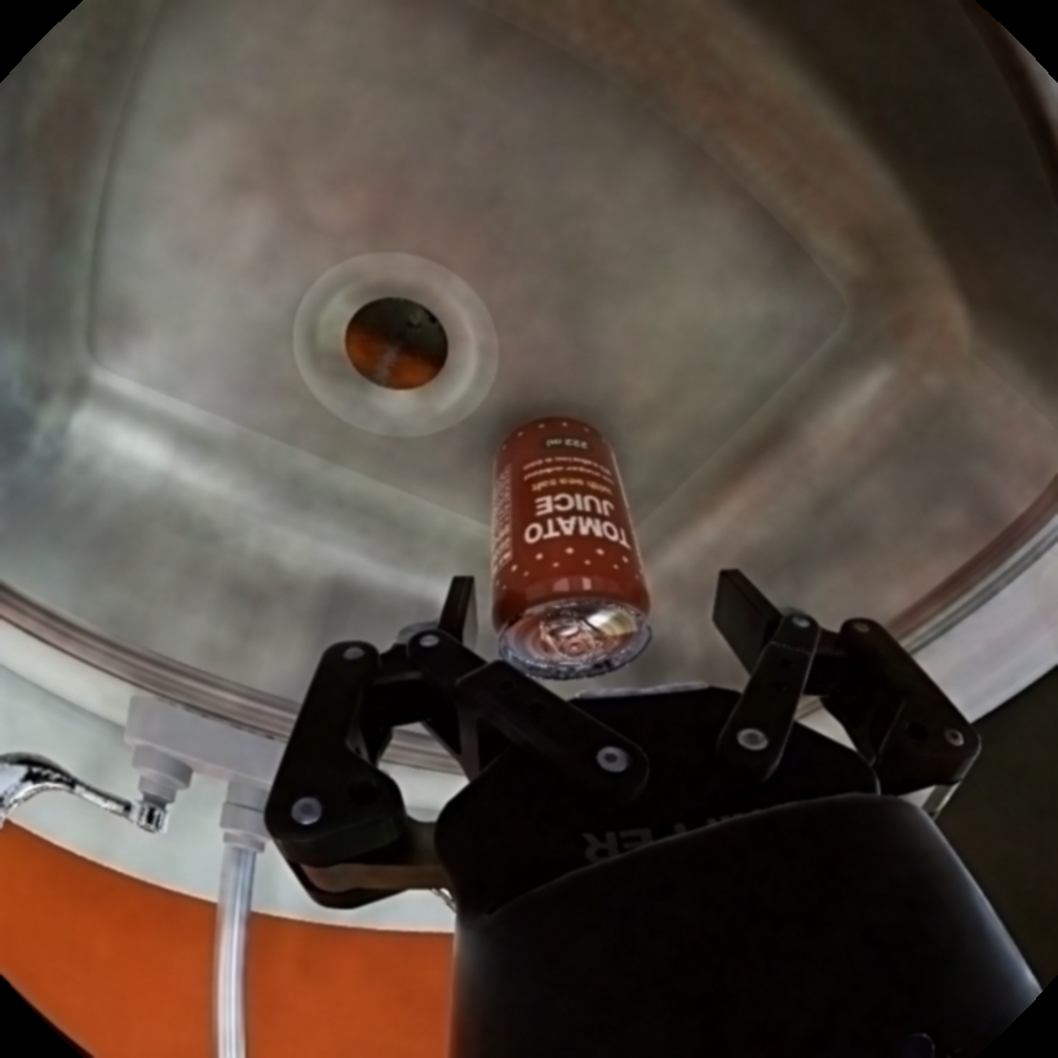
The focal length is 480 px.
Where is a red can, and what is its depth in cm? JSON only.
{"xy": [587, 569], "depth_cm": 14.6}
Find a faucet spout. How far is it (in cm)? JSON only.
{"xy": [230, 966], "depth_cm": 12.5}
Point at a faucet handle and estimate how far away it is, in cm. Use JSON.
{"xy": [51, 780], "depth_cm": 12.1}
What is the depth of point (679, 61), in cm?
9.7
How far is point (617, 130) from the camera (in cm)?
12.1
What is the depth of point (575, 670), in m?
0.179
